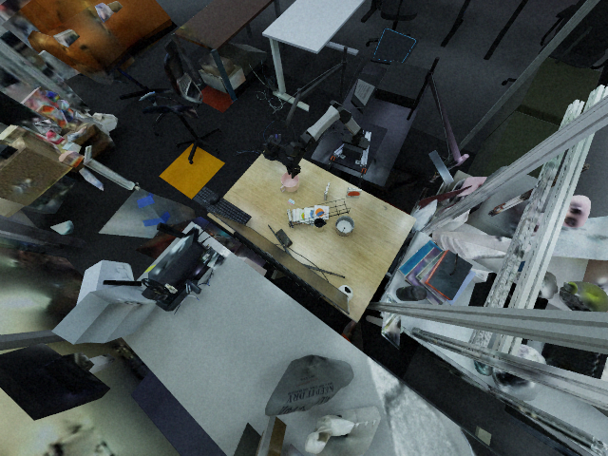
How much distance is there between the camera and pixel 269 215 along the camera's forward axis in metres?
1.411

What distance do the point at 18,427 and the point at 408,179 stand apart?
123.91 inches

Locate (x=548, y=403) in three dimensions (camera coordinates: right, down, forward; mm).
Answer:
(1206, 864, 1008)

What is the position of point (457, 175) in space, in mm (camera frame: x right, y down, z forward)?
(1240, -426, 1653)

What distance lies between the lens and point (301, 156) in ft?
3.872

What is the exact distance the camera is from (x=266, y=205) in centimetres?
143.7

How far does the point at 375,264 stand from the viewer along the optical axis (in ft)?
4.086

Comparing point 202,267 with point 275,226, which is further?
point 275,226

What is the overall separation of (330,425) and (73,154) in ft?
8.215

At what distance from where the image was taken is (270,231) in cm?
137.0

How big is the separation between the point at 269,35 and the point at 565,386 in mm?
3095

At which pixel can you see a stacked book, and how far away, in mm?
(442, 269), 1101 mm

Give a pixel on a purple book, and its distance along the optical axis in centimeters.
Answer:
[410,277], 116.6 centimeters

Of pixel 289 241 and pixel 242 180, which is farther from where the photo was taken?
pixel 242 180

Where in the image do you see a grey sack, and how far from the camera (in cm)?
[303, 393], 79.1 cm

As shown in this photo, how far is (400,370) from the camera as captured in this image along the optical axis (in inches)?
66.14

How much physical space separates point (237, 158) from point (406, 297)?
2352 mm

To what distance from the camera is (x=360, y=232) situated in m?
1.322

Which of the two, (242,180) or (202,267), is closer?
(202,267)

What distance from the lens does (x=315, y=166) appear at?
151.7cm

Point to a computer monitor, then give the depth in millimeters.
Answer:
(247, 242), 935 millimeters
